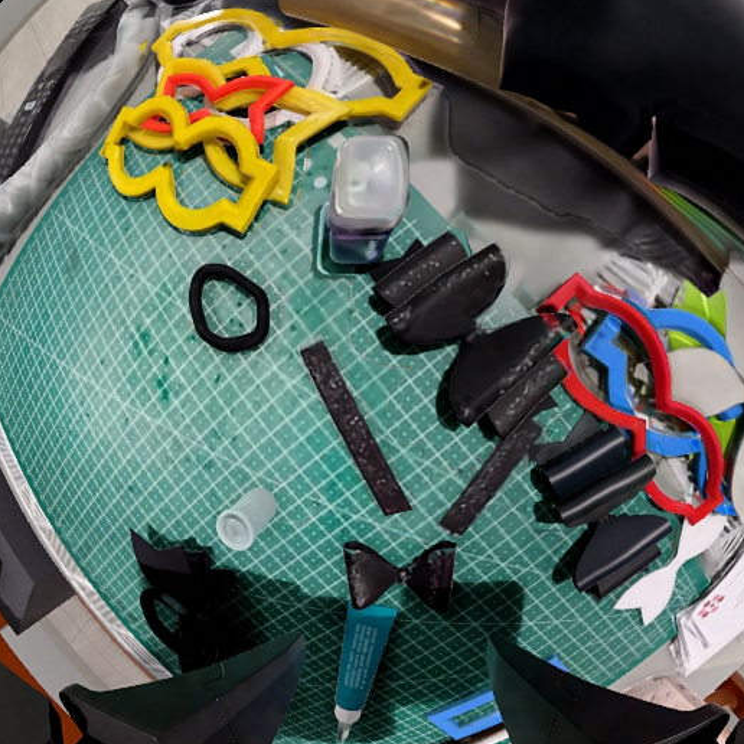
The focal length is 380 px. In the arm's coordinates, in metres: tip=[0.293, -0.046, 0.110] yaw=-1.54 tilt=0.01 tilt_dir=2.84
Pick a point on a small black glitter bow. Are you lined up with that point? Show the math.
Small black glitter bow: pixel (378, 574)
Spot straight below the gripper: (399, 574)
Gap right in the image ~ -0.009 m
Gap up in the image ~ -0.001 m
Image right, in the arm's axes = (cos(yaw), sin(yaw)) = (cos(-1.54), sin(-1.54)) = (0.031, -1.000)
Image up, in the arm's axes = (-sin(yaw), cos(yaw)) = (1.000, 0.031)
Move = gap right * image right + gap up * image up = -0.009 * (0.031, -1.000) + (-0.001) * (1.000, 0.031) = (-0.001, 0.009) m
Goal = tip + move = (0.293, -0.046) + (-0.001, 0.009) = (0.292, -0.037) m
Length of the move = sqrt((-0.001)**2 + 0.009**2) = 0.009 m
Lined up (within 0.02 m)? 0.009 < 0.02, so yes
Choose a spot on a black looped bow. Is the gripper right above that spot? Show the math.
Black looped bow: pixel (600, 483)
Spot straight below the gripper: (399, 574)
Gap right in the image ~ 0.081 m
Gap up in the image ~ 0.044 m
Image right, in the arm's axes = (cos(yaw), sin(yaw)) = (cos(-1.54), sin(-1.54)) = (0.031, -1.000)
Image up, in the arm's axes = (-sin(yaw), cos(yaw)) = (1.000, 0.031)
Move = gap right * image right + gap up * image up = 0.081 * (0.031, -1.000) + 0.044 * (1.000, 0.031) = (0.047, -0.080) m
Goal = tip + move = (0.293, -0.046) + (0.047, -0.080) = (0.340, -0.126) m
Length of the move = sqrt(0.047**2 + (-0.080)**2) = 0.093 m
Lined up (within 0.02 m)? 0.093 >= 0.02, so no
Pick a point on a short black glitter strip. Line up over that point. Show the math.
Short black glitter strip: pixel (509, 452)
Spot straight below the gripper: (399, 574)
Gap right in the image ~ 0.046 m
Gap up in the image ~ 0.055 m
Image right, in the arm's axes = (cos(yaw), sin(yaw)) = (cos(-1.54), sin(-1.54)) = (0.031, -1.000)
Image up, in the arm's axes = (-sin(yaw), cos(yaw)) = (1.000, 0.031)
Move = gap right * image right + gap up * image up = 0.046 * (0.031, -1.000) + 0.055 * (1.000, 0.031) = (0.056, -0.044) m
Goal = tip + move = (0.293, -0.046) + (0.056, -0.044) = (0.349, -0.090) m
Length of the move = sqrt(0.056**2 + (-0.044)**2) = 0.071 m
Lined up before moving (within 0.02 m)? 0.071 >= 0.02, so no
